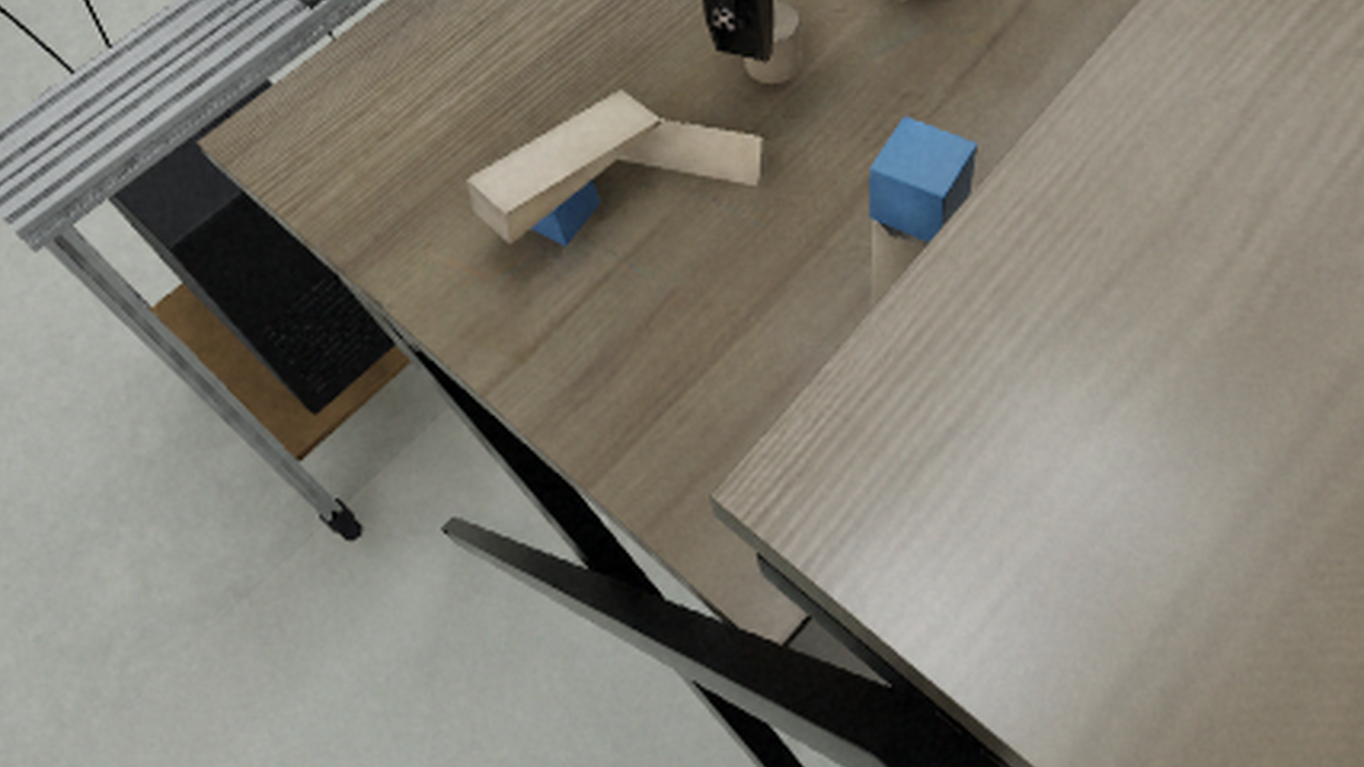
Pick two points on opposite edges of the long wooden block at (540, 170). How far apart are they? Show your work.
Physical size: about 9.5 cm
Edges: (482, 217), (632, 97)
Size in pixels = sqrt((632 - 482)^2 + (217 - 97)^2) = 192 px
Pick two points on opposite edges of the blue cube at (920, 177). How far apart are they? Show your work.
Physical size: about 3.8 cm
Edges: (899, 229), (940, 131)
Size in pixels = sqrt((940 - 899)^2 + (229 - 131)^2) = 106 px
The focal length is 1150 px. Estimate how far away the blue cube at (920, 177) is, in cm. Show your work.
Distance from the camera = focal length * physical size / size in pixels = 1150 * 3.8 / 106 = 41.2 cm
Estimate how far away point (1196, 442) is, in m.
0.32
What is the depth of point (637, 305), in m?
0.53
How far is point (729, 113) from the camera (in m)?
0.58
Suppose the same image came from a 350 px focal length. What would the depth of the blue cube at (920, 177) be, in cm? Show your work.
Distance from the camera = focal length * physical size / size in pixels = 350 * 3.8 / 106 = 12.5 cm
